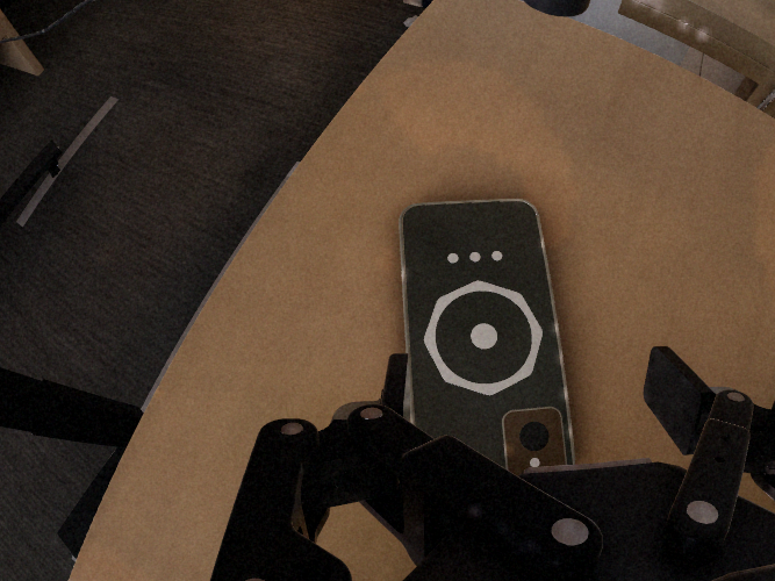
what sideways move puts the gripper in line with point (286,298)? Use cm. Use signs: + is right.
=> -10.9
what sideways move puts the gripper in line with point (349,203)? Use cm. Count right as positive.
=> -7.9
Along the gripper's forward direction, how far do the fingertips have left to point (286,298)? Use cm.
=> 7.6
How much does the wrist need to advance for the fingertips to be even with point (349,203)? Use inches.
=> 4.4
